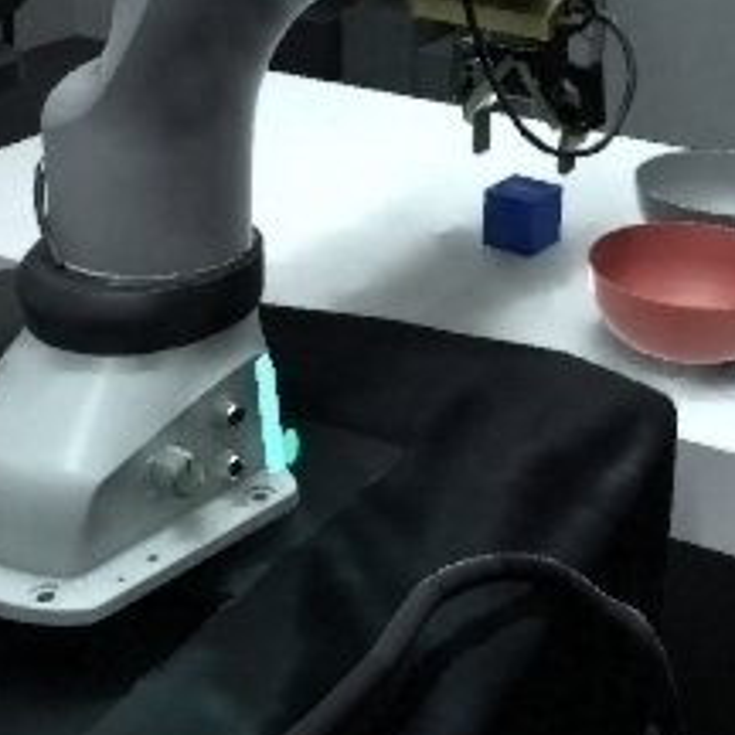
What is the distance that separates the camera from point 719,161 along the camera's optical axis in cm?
131.7

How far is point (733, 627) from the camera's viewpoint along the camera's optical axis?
1949 mm

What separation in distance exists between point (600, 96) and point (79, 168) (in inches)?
23.60

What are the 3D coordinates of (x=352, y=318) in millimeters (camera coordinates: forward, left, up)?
(1033, 11, 37)

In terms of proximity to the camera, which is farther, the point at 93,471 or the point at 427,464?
the point at 427,464

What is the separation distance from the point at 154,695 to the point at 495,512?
218mm

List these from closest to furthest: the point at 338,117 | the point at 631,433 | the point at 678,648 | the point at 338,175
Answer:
the point at 631,433 < the point at 338,175 < the point at 338,117 < the point at 678,648

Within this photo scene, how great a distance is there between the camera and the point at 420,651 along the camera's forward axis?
0.691m

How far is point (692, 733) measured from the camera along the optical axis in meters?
1.772

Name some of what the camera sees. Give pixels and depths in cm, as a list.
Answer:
- blue cube (515,202): 123.7 cm

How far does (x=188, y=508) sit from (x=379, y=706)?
164mm

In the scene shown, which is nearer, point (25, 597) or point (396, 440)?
point (25, 597)

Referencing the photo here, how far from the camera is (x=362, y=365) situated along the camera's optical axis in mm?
968

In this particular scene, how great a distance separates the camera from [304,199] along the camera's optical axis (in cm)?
138.5

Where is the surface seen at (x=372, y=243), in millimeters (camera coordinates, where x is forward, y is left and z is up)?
(1287, -5, 115)

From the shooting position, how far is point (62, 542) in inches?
27.84

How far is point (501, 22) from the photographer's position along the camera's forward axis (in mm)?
1087

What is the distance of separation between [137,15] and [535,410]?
38.4cm
